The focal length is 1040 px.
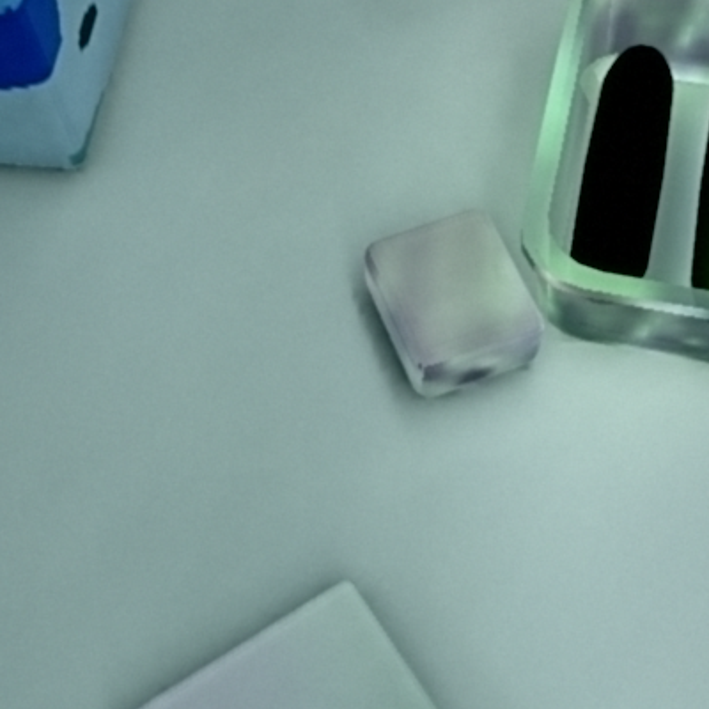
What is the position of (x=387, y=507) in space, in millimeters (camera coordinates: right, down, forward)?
(14, 63, 424)

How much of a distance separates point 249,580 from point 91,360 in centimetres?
12.7

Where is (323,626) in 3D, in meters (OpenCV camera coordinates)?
(-0.012, 0.102, 0.380)

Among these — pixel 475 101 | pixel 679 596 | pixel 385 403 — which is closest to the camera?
pixel 679 596

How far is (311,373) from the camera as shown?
18.02 inches

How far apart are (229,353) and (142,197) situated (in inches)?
3.86

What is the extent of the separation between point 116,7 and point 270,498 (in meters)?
0.274

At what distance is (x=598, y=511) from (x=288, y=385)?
0.143 m

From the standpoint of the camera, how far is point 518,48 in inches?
21.47

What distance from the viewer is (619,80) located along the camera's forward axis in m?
0.486

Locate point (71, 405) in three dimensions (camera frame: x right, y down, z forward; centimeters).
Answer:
(-12.3, 2.3, 45.6)

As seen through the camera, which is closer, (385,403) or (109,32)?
(385,403)

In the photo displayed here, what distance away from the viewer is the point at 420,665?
1.282ft

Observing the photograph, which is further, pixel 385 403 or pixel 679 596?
pixel 385 403

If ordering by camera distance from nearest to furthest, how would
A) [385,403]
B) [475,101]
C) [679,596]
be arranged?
[679,596] < [385,403] < [475,101]

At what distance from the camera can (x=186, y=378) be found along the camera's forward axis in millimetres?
460

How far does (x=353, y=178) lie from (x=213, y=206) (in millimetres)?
68

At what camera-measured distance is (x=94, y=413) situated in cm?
45.4

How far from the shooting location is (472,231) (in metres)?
0.451

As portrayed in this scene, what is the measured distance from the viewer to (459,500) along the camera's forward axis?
1.391 ft

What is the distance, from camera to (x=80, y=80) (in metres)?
0.504

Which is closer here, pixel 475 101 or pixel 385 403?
pixel 385 403
